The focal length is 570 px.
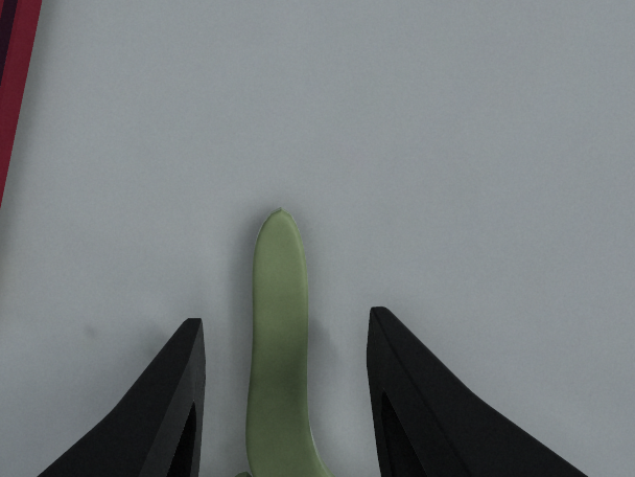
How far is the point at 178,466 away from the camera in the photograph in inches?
3.96

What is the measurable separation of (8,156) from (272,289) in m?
0.059

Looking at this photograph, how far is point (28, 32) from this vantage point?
10.6 centimetres

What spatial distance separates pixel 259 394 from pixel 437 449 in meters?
0.052

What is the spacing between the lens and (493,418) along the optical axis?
0.246 ft

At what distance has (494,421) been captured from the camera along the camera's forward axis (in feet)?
0.244

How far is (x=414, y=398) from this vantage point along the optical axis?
83 mm

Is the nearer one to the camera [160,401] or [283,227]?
[160,401]

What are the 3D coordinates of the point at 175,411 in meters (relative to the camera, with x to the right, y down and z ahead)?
(-0.021, 0.024, 0.086)

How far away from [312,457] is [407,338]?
41 mm

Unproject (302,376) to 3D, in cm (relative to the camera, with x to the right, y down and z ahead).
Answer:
(-0.3, 2.6, 12.0)

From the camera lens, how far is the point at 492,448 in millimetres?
69

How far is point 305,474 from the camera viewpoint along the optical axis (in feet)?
0.404

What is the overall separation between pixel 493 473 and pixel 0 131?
0.332 ft

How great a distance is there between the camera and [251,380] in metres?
0.120

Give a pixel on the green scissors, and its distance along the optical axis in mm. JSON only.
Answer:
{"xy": [292, 464], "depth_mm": 123}
